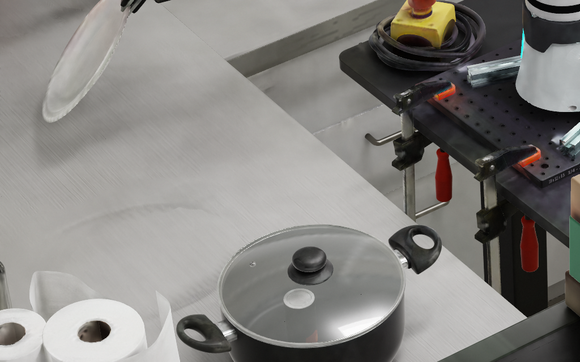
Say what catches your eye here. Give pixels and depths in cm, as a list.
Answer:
- white plate [100,46]: 346.8 cm
- glass pot lid [354,294]: 295.7 cm

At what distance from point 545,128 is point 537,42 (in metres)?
0.129

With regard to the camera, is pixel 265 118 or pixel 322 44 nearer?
pixel 265 118

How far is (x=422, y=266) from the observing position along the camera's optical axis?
303.2cm

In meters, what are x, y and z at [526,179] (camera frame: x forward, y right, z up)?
(3.177, 0.326, 0.003)

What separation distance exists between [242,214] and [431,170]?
0.810 meters

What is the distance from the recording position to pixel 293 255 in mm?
2980

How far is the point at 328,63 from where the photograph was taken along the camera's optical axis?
149.61 inches

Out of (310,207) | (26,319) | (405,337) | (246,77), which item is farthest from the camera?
(246,77)

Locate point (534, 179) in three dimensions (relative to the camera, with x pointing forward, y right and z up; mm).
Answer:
(3162, 336, 2)

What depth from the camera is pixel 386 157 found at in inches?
156.54

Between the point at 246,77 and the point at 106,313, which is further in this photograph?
the point at 246,77

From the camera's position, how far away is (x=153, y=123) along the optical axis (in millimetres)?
3510

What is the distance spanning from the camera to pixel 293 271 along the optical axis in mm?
2984

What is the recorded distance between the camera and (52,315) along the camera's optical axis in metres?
2.836

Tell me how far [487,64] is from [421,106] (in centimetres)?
11.3

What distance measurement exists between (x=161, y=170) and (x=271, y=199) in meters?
0.186

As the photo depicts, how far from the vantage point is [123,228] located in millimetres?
3306
